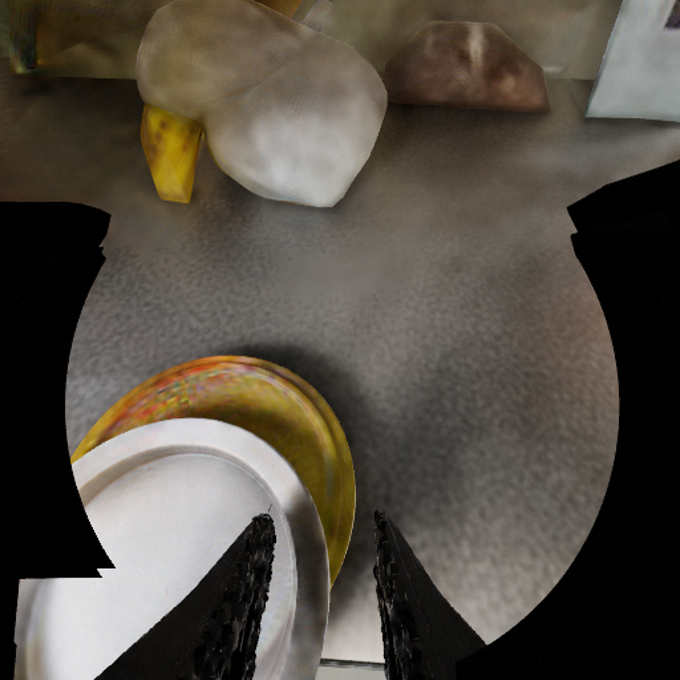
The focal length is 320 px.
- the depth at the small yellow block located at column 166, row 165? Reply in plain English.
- Depth: 224 mm.
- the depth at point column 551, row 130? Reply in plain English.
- Depth: 279 mm.
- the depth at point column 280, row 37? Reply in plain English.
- Depth: 192 mm.
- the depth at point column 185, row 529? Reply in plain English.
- Depth: 113 mm.
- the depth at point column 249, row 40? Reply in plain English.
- Depth: 185 mm.
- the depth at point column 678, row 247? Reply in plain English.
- Depth: 14 mm.
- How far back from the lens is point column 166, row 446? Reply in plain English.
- Its depth is about 119 mm.
